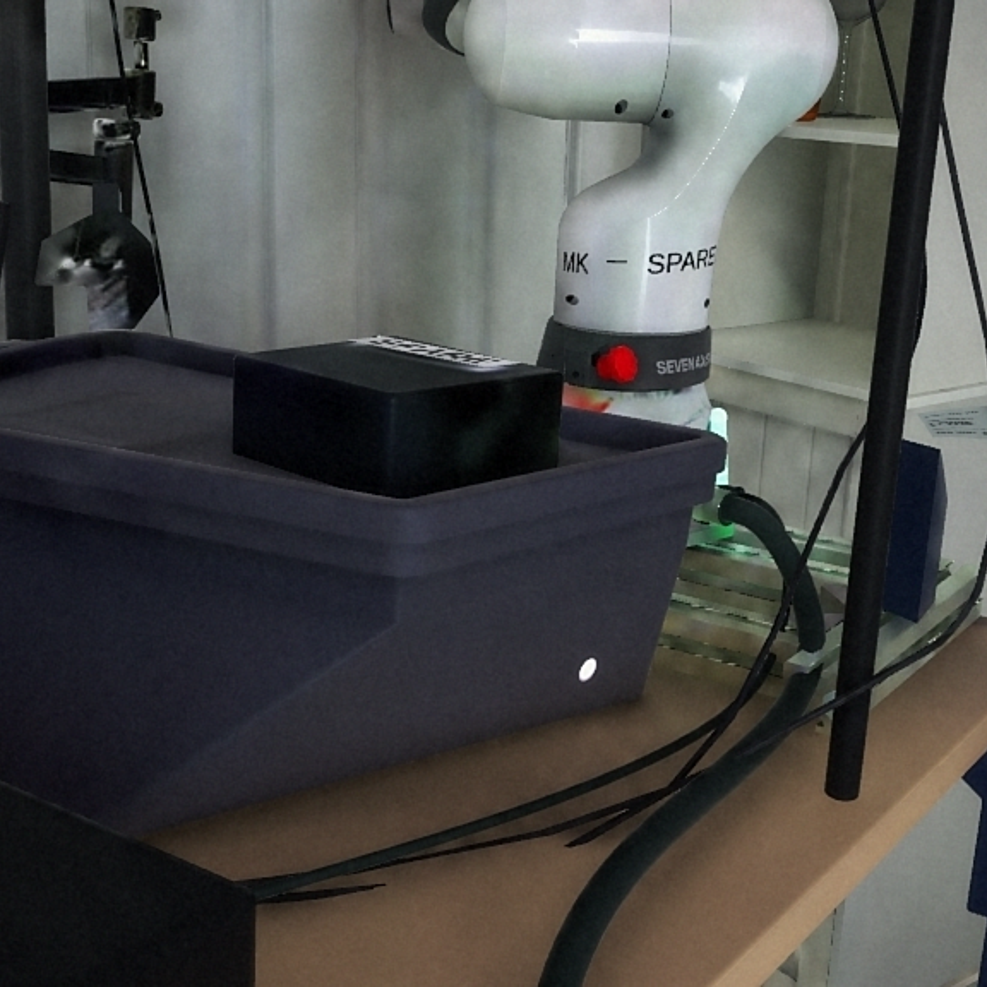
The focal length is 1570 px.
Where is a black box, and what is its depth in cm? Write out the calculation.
Position in the image: (386, 444)
Endpoints: (233, 417), (562, 417)
Size in pixels = 562 - 233 = 329 px
Real size ≈ 17.2 cm
Depth = focal length * real size / size in pixels = 1570 * 17.2 / 329 = 82.1 cm
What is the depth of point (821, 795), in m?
0.83
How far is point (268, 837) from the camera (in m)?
0.76
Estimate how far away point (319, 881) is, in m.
0.69
